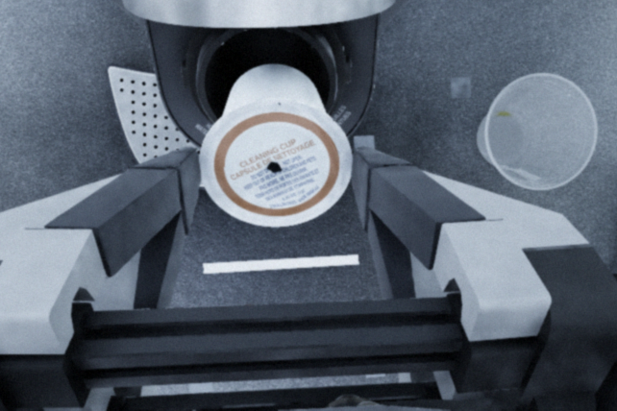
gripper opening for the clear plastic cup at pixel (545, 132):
4 in
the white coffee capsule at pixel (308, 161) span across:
2 in
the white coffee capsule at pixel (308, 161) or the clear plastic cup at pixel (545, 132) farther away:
the clear plastic cup
